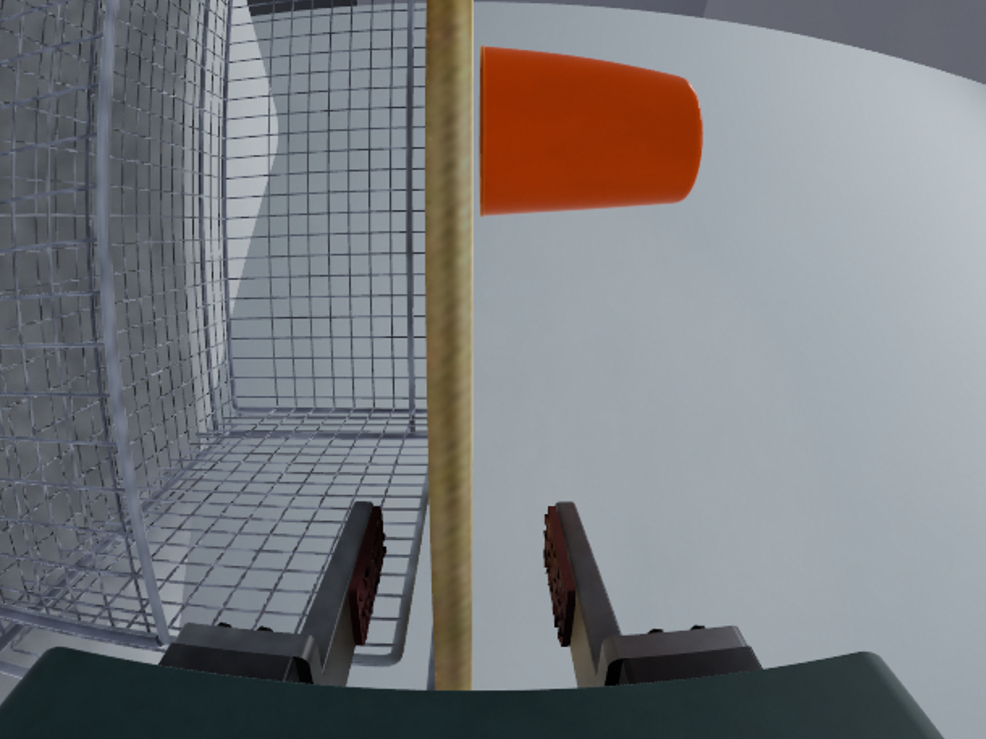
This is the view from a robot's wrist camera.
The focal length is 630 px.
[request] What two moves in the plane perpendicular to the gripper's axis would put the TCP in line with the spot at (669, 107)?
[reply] Right by 7.5 cm, up by 12.4 cm
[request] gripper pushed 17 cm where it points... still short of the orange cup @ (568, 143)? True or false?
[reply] False
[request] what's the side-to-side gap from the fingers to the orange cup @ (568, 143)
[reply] Right by 3.6 cm
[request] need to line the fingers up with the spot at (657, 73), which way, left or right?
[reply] Right
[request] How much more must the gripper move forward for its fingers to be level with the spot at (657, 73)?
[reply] 9.3 cm
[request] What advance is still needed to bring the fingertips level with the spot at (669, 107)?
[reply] 8.0 cm
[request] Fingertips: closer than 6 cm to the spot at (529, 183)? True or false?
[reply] False
